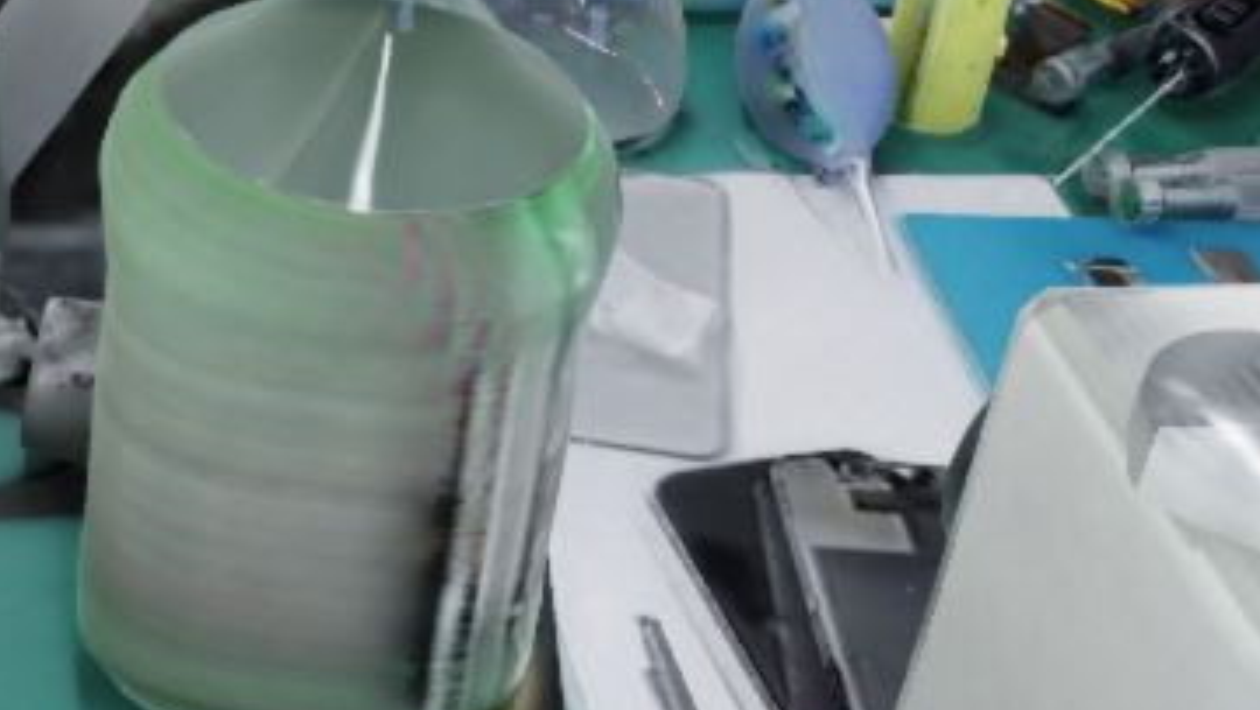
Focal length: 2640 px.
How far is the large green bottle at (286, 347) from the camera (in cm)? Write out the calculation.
Actual size ≈ 9.6 cm
Opposite edges: (102, 337), (580, 364)
Apparent size = √((580 - 102)² + (364 - 337)²) = 479 px
Depth = focal length × actual size / apparent size = 2640 × 9.6 / 479 = 52.9 cm
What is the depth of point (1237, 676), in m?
0.240
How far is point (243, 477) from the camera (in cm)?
52.5
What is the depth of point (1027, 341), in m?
0.279
